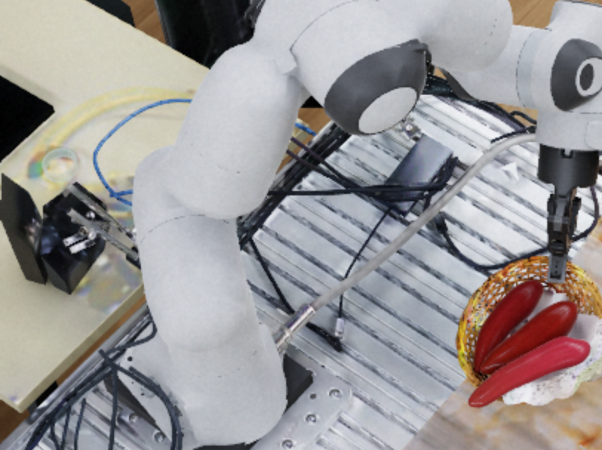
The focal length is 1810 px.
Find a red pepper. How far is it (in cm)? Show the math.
Pixel: (567, 358)
Opposite edges: (473, 393), (588, 342)
Size in the image = √((588 − 473)² + (393 − 342)²) = 126 px
True size ≈ 15.2 cm
Depth = focal length × true size / size in the image = 1810 × 15.2 / 126 = 218.3 cm
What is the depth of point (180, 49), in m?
2.94
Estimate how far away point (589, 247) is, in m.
2.41
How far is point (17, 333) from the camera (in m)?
2.43
